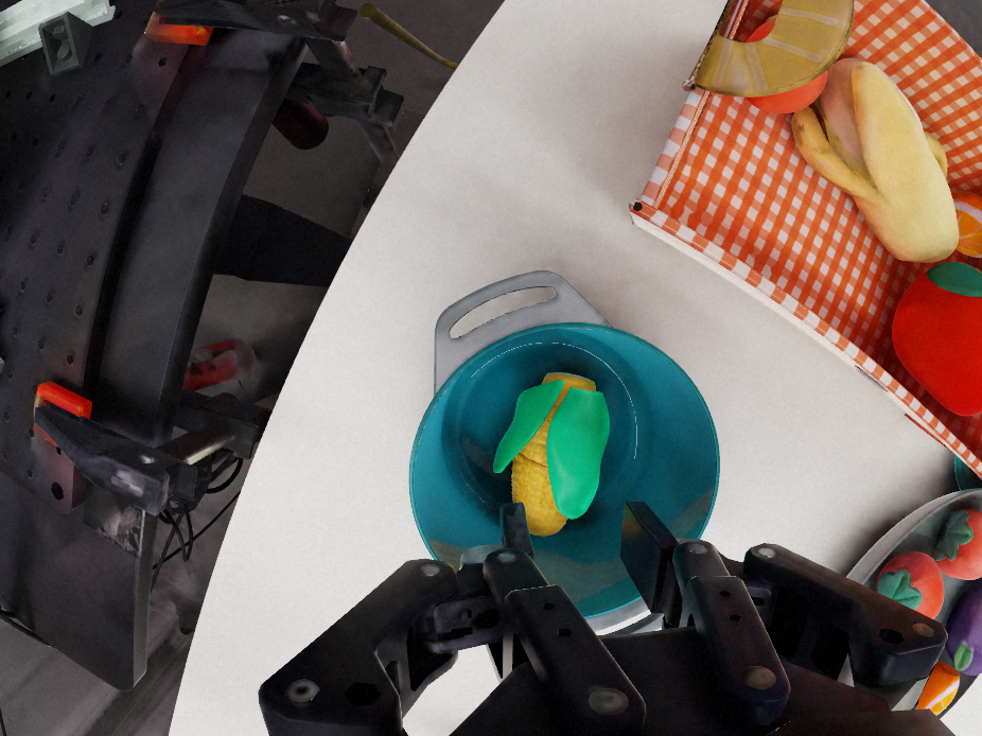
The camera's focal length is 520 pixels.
I'd like to know the vertical offset, gripper frame, from my fingers' line to the red plush fruit at column 948, row 352.
Just 0.066 m up.
The yellow plush banana at column 897, row 196: lateral and vertical shift needed to align the TCP?
It needs 0.167 m to the right and 0.138 m up.
From the fingertips, how far forward (along the gripper axis) is the yellow corn at column 556, row 485?
Looks like 0.051 m.
Does the hand's line of travel pass point column 554, row 496 at a distance of 0.02 m or less? Reply YES or NO.
YES.
Before grasping the red plush fruit at column 948, row 352, does the gripper need to go left? Reply YES or NO.
NO.
Operator question: is point column 685, row 5 on the right of the gripper? Reply YES or NO.
YES.
